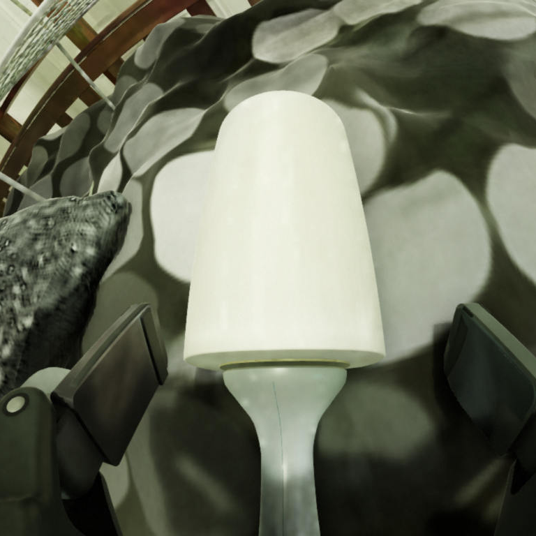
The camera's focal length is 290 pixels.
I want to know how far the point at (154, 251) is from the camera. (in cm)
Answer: 15.5 cm, roughly.
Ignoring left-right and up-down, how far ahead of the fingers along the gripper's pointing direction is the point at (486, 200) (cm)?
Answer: That'd be 2.7 cm.
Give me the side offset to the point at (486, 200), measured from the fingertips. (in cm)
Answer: Looks like 7.3 cm to the right.
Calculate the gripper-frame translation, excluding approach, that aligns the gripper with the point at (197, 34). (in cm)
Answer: Move 12.2 cm to the left and 22.2 cm up.
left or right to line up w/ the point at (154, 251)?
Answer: From what I can see, left.
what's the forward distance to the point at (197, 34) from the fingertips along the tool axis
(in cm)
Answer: Estimated 26.9 cm.
